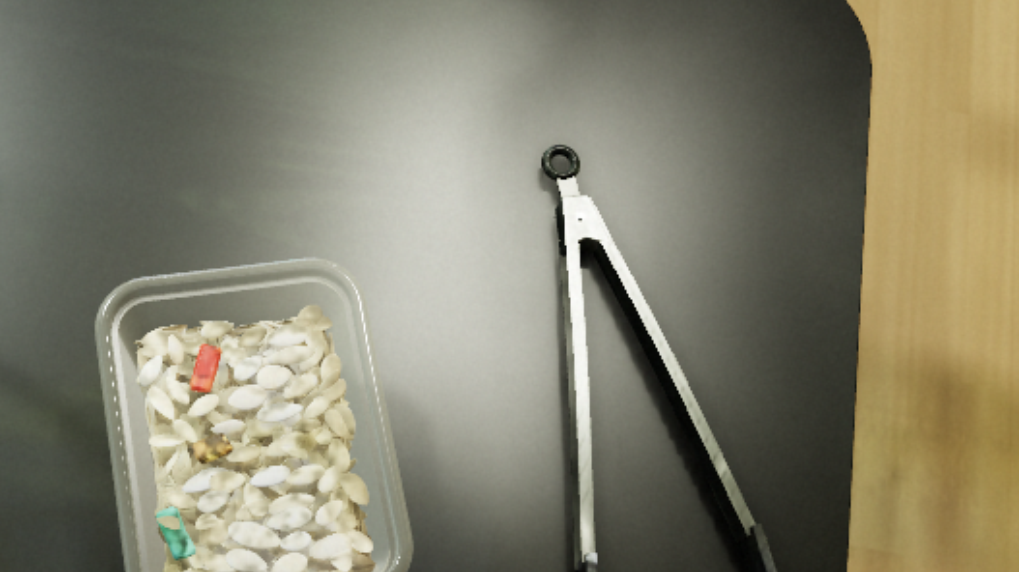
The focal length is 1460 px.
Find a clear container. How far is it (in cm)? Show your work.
Position in the image: (279, 296)
Edge pixels: (110, 460), (388, 421)
Apparent span = √((388 − 110)² + (460 − 421)²) = 281 px
Physical span ≈ 13.7 cm
Distance = focal length × physical span / apparent span = 1460 × 13.7 / 281 = 71.2 cm
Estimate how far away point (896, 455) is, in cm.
158.3
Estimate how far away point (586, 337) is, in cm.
82.2
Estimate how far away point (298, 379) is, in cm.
75.2
